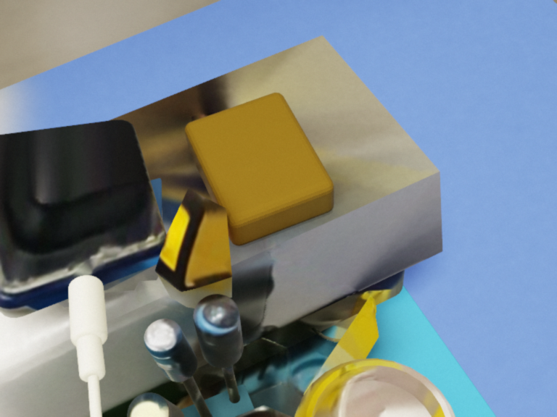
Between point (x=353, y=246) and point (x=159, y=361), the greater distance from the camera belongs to point (x=353, y=246).
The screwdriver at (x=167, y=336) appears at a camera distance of 15 inches.
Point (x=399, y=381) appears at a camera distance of 18 inches.
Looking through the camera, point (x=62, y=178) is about 17 inches away.
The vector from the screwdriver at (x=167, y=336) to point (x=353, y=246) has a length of 5 inches.
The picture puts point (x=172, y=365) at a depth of 15 inches.
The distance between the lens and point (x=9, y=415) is 17 inches.
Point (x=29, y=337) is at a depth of 16 inches.
